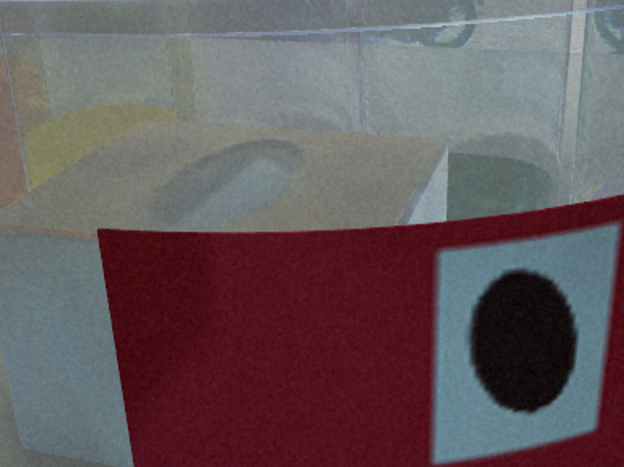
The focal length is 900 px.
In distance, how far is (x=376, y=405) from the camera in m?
0.050

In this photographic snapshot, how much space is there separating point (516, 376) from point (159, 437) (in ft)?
0.068

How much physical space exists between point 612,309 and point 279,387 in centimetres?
1.9

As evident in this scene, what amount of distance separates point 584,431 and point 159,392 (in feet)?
0.083

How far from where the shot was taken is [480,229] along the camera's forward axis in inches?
1.83

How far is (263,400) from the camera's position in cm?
5.0

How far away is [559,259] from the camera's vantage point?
4.8cm

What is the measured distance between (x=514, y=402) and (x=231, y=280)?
18 millimetres

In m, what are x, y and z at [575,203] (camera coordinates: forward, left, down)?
(0.047, -0.014, -0.002)

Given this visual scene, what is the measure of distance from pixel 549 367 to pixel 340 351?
1.2 centimetres

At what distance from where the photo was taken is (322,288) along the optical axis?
4.7 centimetres

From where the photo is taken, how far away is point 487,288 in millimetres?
48

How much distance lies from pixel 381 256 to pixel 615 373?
0.018 meters

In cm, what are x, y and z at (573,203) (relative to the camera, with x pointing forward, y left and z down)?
(4.7, -1.4, -0.2)

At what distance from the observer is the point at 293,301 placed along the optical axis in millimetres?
47

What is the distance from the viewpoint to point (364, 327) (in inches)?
1.89

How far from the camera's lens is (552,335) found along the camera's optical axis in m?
0.050

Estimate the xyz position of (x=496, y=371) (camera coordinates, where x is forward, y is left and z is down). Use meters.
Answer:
(0.050, -0.010, 0.008)
